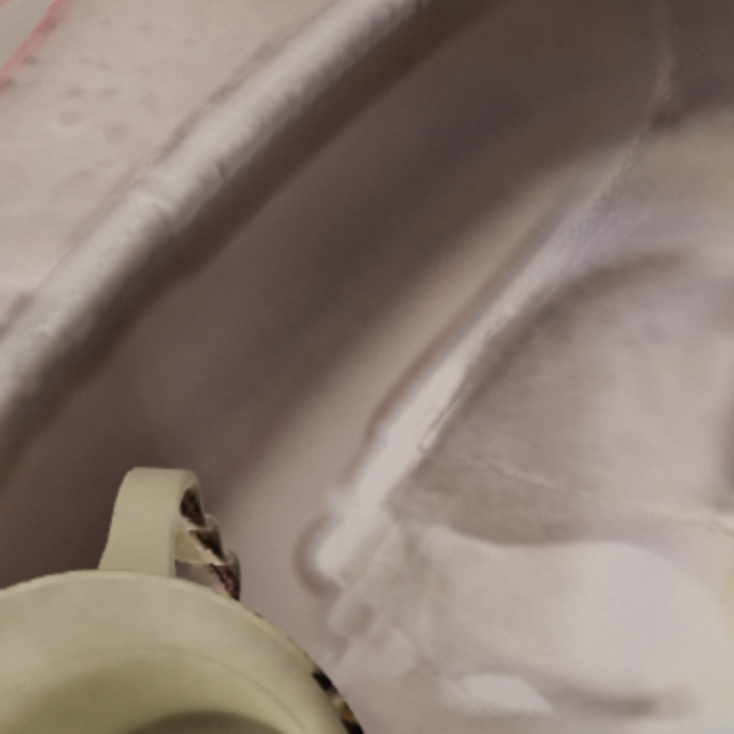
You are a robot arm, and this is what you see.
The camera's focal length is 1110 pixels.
Say the depth of the spot at pixel x=373, y=593. Report lengths in m. Reply in plain English.
Answer:
Roughly 0.288 m.
Distance of the spot at pixel x=234, y=232 from the lens, in m? Reply in plain English.
Answer:
About 0.245 m.
Please report the distance between the lens and the spot at pixel x=577, y=93. Report lengths in m. Reply in plain English.
Answer:
Estimated at 0.316 m.
distance from the spot at pixel x=373, y=593 to the spot at pixel x=57, y=236, in m? Reply in plain English.
Answer:
I get 0.127 m.
Estimate the real-world distance between the spot at pixel x=234, y=232 and the spot at pixel x=205, y=426. Report lengths in m. Reply in plain English.
Answer:
About 0.055 m apart.
Measure the spot at pixel x=577, y=93 to the spot at pixel x=210, y=691, straight line. Report lengths in m. Reply in plain English.
Answer:
Roughly 0.195 m in a straight line.
